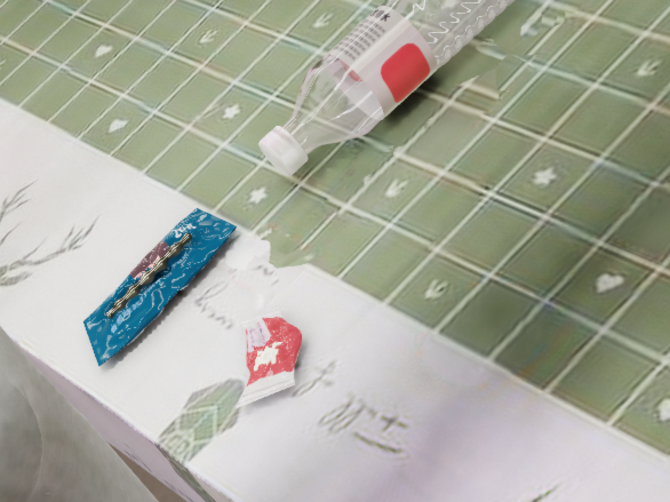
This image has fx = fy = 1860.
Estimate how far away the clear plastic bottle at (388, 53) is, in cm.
125.4
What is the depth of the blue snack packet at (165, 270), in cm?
128.1
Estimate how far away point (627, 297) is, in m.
1.049
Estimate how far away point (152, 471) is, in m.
1.277
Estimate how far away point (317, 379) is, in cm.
112.6
